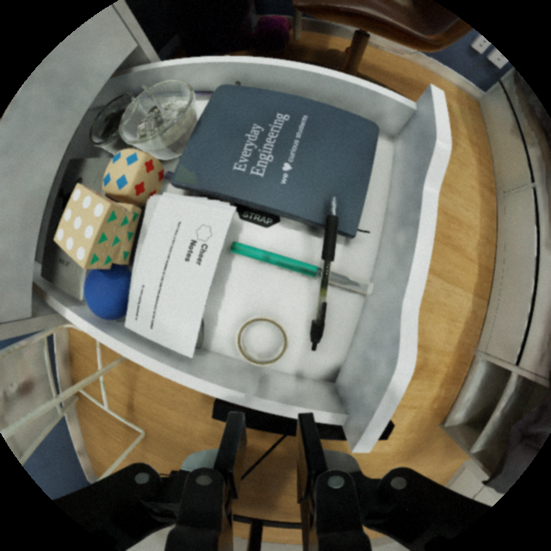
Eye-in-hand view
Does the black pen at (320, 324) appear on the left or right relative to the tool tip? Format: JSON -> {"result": "right"}
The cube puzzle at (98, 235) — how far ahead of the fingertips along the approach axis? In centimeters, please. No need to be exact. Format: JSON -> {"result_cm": 4}
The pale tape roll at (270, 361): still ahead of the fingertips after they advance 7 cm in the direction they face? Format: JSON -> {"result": true}
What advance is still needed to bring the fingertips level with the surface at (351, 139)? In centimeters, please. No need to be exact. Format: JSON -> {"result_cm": 9}
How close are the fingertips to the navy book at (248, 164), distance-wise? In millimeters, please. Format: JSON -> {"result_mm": 196}
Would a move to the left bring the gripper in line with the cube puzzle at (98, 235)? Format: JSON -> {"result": true}
